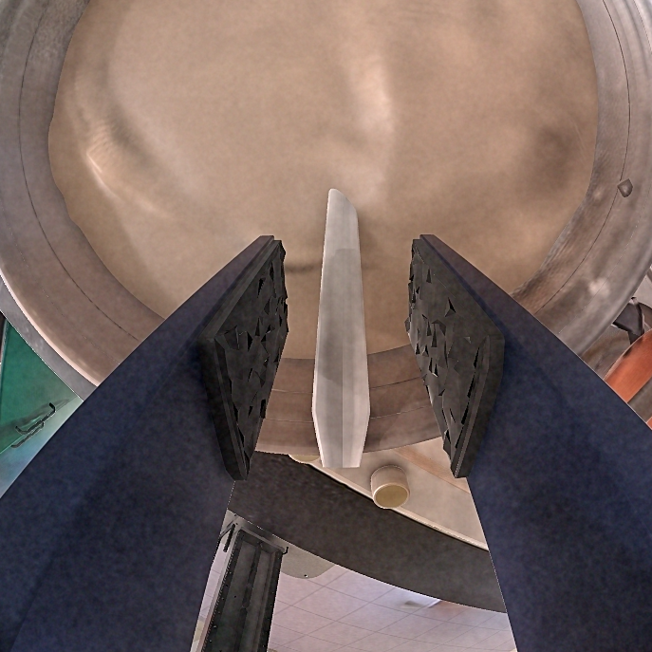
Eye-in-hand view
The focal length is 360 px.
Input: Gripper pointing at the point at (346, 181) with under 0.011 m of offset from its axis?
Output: No
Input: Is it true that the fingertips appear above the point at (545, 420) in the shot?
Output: Yes.
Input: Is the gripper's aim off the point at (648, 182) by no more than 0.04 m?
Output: No
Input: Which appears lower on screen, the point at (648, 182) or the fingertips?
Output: In the camera image, the fingertips appear lower than the point at (648, 182).
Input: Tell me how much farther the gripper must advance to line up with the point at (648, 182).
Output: Close to 0.007 m.
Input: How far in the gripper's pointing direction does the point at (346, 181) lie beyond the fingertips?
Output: Approximately 0.036 m.
